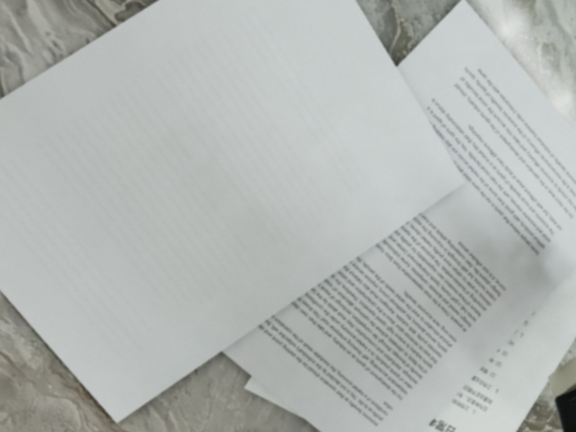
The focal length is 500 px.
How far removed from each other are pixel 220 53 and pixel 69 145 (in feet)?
0.37

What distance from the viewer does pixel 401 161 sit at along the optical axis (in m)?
0.35

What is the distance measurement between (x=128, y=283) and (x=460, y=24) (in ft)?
0.95

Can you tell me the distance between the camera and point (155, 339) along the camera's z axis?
0.36 metres

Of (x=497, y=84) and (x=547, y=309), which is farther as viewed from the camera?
(x=547, y=309)

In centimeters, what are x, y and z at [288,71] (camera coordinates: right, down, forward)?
(0.2, -9.7, 34.0)

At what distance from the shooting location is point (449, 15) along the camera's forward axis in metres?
0.34

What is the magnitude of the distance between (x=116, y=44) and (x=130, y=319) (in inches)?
7.00

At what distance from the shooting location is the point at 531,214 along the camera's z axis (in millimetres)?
356

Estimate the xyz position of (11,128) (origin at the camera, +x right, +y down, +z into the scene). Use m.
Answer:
(-0.167, -0.054, 0.342)

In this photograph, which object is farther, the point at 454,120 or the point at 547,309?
the point at 547,309

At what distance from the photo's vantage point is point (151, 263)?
0.35 meters

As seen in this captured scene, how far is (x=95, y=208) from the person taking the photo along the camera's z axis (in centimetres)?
34.9

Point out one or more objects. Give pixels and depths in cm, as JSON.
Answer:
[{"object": "white paper sheet", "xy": [229, 125], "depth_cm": 34.3}, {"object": "printed paper sheet", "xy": [463, 261], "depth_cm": 35.9}]

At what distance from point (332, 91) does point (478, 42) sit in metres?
0.11

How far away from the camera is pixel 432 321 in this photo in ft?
1.20

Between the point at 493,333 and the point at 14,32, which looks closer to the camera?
the point at 14,32

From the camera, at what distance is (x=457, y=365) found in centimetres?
36.9
